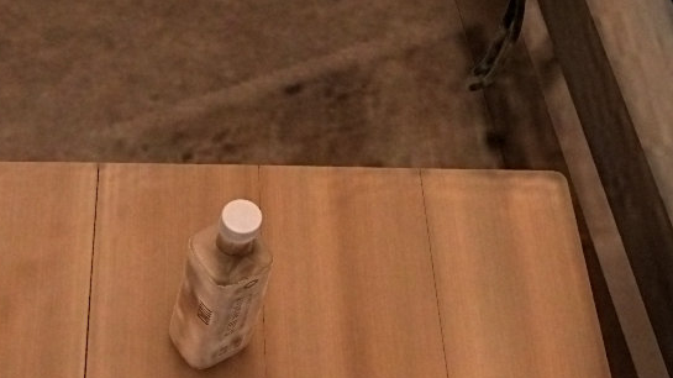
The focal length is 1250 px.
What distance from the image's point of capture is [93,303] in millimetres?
1092

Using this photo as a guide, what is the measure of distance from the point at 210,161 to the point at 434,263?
2.211 ft

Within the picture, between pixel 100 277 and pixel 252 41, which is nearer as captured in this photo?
pixel 100 277

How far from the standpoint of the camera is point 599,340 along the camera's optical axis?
1126 millimetres

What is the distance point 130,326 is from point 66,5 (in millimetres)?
950

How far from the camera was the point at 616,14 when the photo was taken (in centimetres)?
144.4

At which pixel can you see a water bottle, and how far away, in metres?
(231,306), 0.977 metres

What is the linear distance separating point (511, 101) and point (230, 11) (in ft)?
1.501

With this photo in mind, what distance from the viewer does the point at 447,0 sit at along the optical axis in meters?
2.007

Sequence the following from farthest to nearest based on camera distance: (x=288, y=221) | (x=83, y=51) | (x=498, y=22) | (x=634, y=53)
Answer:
(x=498, y=22) > (x=83, y=51) > (x=634, y=53) > (x=288, y=221)

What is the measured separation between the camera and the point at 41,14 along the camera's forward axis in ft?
6.216

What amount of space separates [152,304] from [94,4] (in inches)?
36.67

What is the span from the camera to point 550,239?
3.895 ft

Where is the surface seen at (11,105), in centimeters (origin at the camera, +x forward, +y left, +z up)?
(178.5, 46.6, 12.0)

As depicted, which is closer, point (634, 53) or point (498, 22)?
point (634, 53)

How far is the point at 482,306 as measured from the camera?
1134 millimetres

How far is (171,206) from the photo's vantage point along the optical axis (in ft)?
3.811

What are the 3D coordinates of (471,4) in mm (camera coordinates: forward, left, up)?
(2003, -216, 297)
